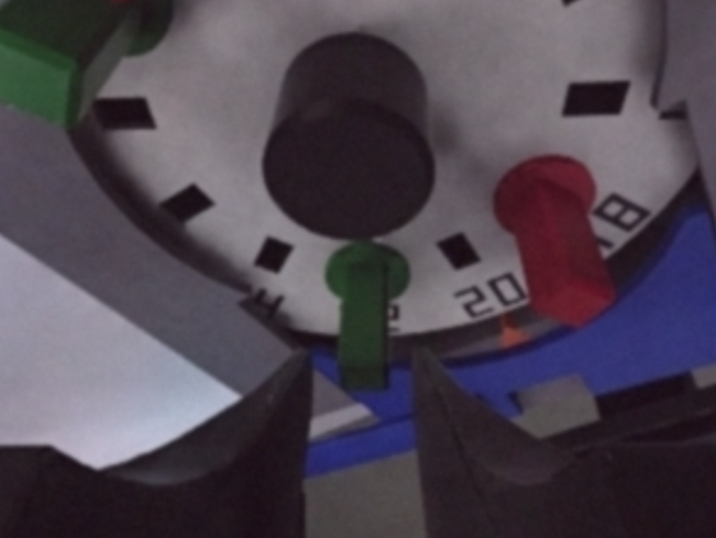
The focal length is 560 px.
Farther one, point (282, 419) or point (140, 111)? Point (140, 111)
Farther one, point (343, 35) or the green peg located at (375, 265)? The green peg located at (375, 265)
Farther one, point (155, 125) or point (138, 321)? Point (138, 321)
